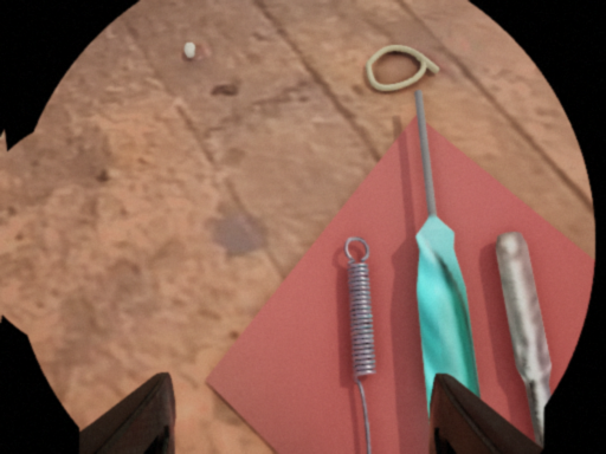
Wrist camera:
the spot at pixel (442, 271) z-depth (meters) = 0.244
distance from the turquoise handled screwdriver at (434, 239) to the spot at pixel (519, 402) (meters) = 0.104
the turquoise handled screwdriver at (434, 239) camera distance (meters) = 0.254
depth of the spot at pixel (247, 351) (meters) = 0.252
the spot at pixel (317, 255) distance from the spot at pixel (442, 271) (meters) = 0.076
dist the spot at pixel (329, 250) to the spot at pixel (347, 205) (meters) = 0.034
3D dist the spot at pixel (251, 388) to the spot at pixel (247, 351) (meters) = 0.020
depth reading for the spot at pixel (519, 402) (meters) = 0.245
